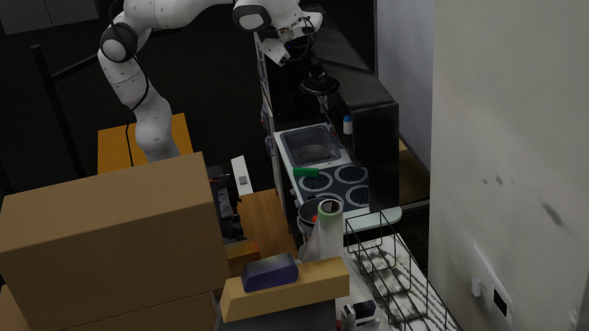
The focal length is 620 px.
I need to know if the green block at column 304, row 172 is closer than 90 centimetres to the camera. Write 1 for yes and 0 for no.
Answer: 0
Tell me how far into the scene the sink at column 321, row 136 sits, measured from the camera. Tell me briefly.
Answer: Approximately 244 centimetres.
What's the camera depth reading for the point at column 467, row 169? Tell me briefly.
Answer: Looks like 136 centimetres.
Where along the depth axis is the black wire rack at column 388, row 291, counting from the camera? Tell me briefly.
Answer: The camera is 124 centimetres from the black wire rack at column 388, row 291.
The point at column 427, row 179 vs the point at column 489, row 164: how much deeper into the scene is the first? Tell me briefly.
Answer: 204 centimetres, approximately.
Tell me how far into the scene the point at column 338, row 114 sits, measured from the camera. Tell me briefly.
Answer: 209 centimetres.
